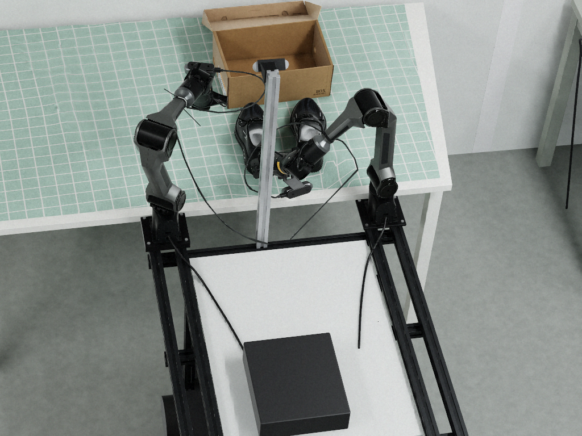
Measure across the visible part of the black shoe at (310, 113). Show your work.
Physical size ≈ 10.3 cm
Edges: (293, 108), (326, 119)
Size in pixels = √((326 − 293)² + (119 − 108)²) = 35 px
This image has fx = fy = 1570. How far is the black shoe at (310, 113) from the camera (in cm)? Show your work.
Depth = focal length × physical size / size in pixels = 1570 × 10.3 / 35 = 462.0 cm
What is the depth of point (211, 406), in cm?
399.6
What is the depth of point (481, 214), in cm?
547.8
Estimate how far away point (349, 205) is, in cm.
547.0
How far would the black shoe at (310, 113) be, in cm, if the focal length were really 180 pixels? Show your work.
Depth = focal length × physical size / size in pixels = 180 × 10.3 / 35 = 53.0 cm
